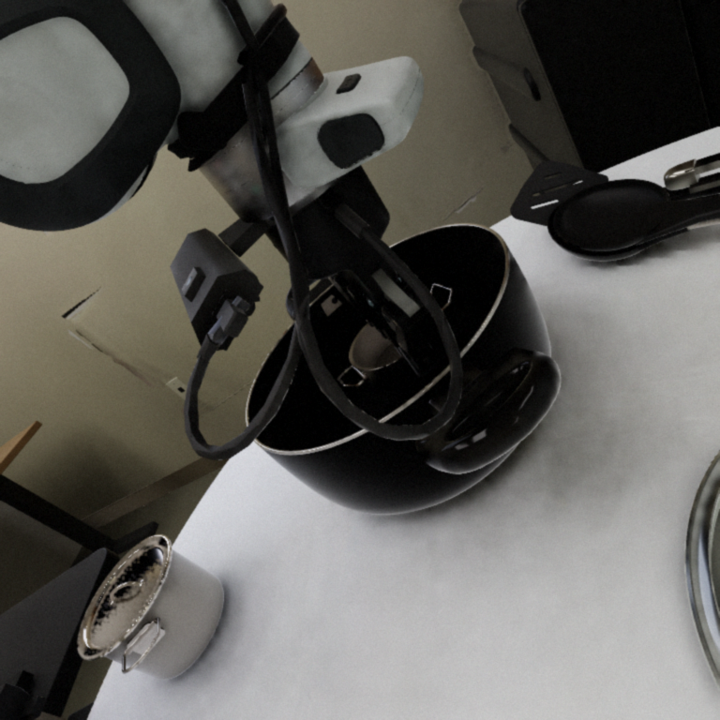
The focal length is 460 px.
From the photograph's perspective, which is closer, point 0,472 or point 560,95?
point 560,95

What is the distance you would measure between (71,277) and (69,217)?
1.725 meters

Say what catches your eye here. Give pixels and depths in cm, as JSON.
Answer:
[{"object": "steel pot lid", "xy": [143, 576], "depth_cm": 37.1}, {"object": "kitchen utensil", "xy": [541, 218], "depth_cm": 45.7}]

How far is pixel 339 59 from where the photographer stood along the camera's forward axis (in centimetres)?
121.8

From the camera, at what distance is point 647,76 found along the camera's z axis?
616 mm

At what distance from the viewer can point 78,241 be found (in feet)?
5.168

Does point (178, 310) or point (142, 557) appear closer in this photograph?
point (142, 557)

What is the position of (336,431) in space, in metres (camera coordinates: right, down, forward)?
(-0.024, 0.071, 0.456)

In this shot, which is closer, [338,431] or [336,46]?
[338,431]

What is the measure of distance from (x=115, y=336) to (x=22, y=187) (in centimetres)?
181.5

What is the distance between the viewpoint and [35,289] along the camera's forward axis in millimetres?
1701

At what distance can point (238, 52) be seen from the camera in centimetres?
21.2

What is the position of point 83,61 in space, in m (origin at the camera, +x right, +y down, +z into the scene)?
(-0.110, -0.119, 0.183)

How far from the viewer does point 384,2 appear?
1.141m

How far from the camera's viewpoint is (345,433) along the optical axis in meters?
0.450

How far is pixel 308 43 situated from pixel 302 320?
1.317m

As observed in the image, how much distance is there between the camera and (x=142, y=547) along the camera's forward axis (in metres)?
0.401

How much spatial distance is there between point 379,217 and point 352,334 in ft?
0.705
